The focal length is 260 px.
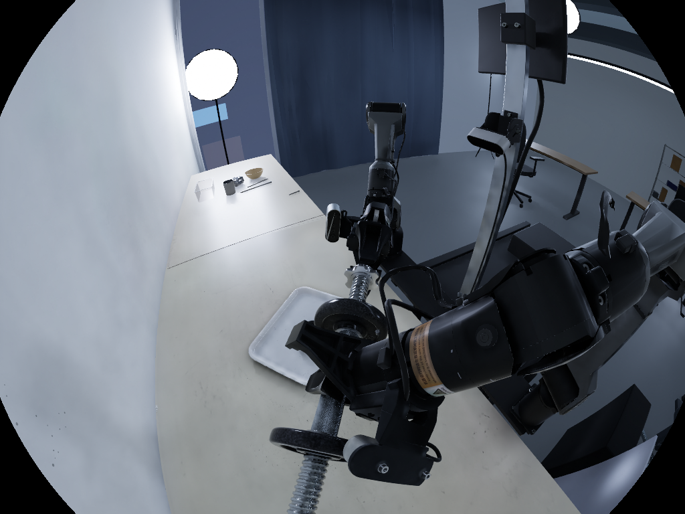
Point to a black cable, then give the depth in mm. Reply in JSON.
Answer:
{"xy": [532, 136], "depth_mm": 353}

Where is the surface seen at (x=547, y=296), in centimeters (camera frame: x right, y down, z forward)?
(10.1, 1.9, 9.7)

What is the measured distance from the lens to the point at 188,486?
289 mm

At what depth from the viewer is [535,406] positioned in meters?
0.306

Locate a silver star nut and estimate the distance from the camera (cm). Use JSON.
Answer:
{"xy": [361, 267], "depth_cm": 35.8}

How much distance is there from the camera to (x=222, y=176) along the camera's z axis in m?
1.683

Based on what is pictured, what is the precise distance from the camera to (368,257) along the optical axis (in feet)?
1.151

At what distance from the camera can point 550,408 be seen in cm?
27.3

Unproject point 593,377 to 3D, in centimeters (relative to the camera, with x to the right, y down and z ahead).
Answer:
(37.9, 18.1, 21.8)

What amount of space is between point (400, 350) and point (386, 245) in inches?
11.92

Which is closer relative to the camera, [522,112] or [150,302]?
[522,112]

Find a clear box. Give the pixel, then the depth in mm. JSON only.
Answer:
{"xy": [207, 193], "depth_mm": 1315}

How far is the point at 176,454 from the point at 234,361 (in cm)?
27.6

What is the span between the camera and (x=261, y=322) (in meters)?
0.639

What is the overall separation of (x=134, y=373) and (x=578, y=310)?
712 mm

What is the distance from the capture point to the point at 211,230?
1047 millimetres

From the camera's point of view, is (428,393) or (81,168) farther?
(81,168)

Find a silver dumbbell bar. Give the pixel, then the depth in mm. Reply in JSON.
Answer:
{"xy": [310, 481], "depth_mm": 153}

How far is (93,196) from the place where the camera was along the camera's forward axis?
40.2cm

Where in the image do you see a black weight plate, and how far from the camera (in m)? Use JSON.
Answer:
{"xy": [291, 441], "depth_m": 0.160}

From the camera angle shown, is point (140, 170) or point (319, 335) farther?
point (140, 170)

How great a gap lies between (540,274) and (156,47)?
6.612ft
